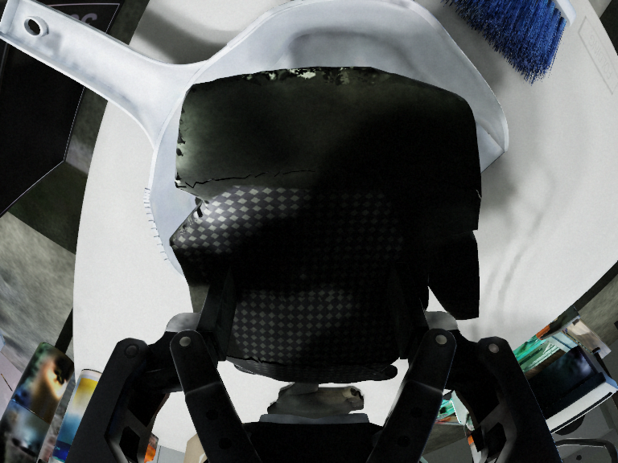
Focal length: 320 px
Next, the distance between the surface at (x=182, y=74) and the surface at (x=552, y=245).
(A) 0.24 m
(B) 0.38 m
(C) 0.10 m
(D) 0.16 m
B

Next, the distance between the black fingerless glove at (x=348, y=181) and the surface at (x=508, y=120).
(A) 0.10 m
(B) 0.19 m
B

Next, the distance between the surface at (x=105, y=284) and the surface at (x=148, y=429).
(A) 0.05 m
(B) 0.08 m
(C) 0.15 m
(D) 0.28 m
D

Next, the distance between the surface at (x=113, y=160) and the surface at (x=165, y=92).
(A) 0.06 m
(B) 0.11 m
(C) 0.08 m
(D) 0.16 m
B

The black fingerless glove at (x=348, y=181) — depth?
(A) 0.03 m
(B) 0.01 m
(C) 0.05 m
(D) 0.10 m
D

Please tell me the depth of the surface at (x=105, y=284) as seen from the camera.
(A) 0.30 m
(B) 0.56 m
A

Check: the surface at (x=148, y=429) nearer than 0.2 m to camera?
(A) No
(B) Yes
B

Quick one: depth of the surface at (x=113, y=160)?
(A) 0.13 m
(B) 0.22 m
B

